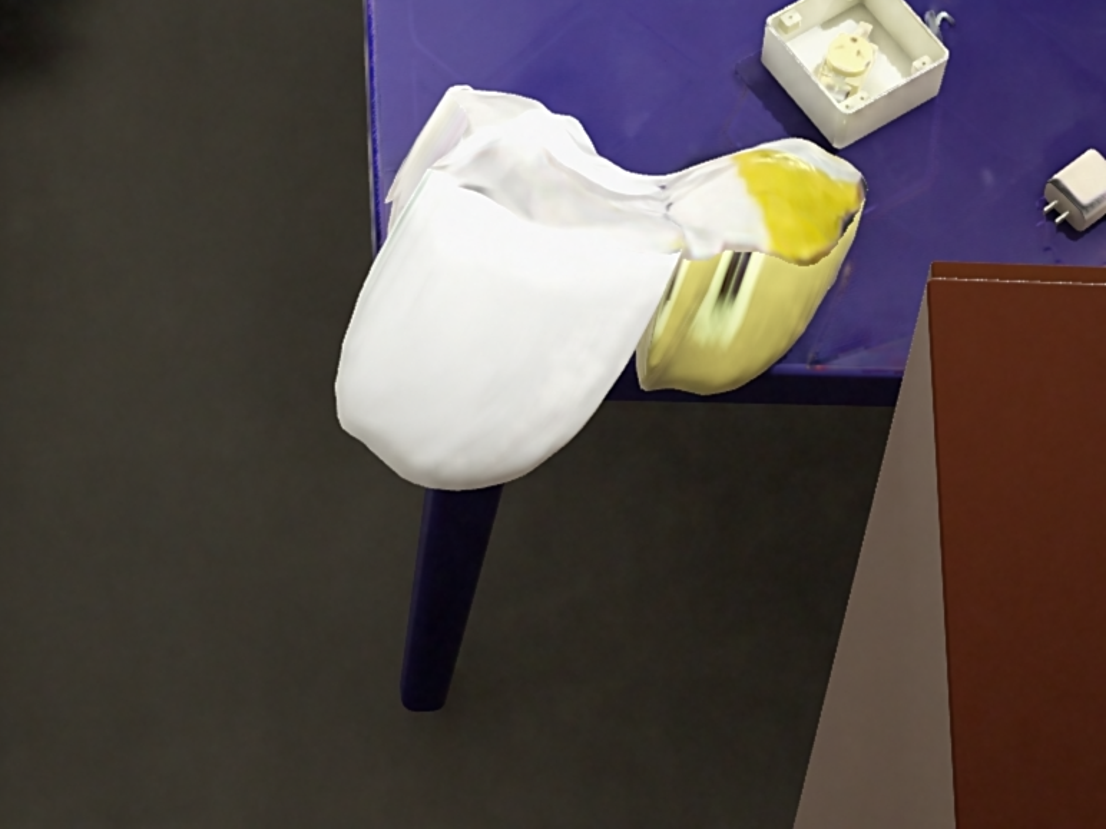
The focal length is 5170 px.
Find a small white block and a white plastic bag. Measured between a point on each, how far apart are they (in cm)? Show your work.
Small white block: pixel (1079, 186), depth ~ 381.9 cm
White plastic bag: pixel (497, 385), depth ~ 361.6 cm
Difference across the image ~ 45.5 cm
Depth difference = 381.9 - 361.6 = 20.3 cm
Total distance = sqrt(difference across the image**2 + depth difference**2) = sqrt(45.5**2 + 20.3**2) = 49.8 cm
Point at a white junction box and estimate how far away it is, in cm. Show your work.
Position in the image: (913, 62)
Edges: (797, 103), (909, 7)
Size in pixels = sqrt((909 - 797)**2 + (103 - 7)**2) = 148 px
Physical size ~ 11.1 cm
Distance = focal length * physical size / size in pixels = 5170 * 11.1 / 148 = 387.8 cm
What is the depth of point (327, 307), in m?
4.506
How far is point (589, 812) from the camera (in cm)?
424.3
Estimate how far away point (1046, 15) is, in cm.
393.8
